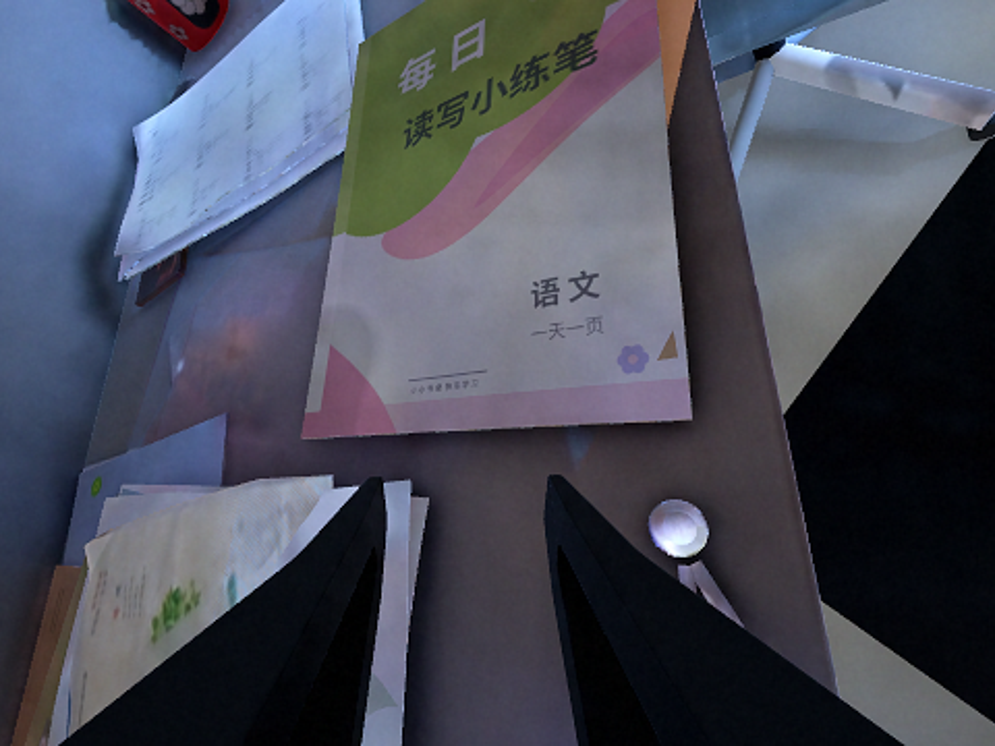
The TCP must translate sideways to align with the white worksheets at pixel (301, 168), by 122 millimetres to the left.
The approach-axis offset between the TCP and the white worksheets at pixel (301, 168) is 329 millimetres.
Compared with the fingertips, the sheet at pixel (421, 510) sits off to the side by 18 millimetres to the left.
From the end effector fingertips to the spot at (370, 328) it is 181 millimetres.
Projected onto the approach axis, the distance from the fingertips to the spot at (243, 202) comes to 345 millimetres.
For the arm to point straight at the sheet at pixel (421, 510), its up/down shift in the gripper's own frame is 94 millimetres down.
Measured from the fingertips in the gripper frame, the spot at (473, 525) lies 6 millimetres to the right, 96 millimetres down and 77 millimetres forward.
Measured along the approach axis, the fingertips are short of the sheet at pixel (421, 510) by 84 millimetres.
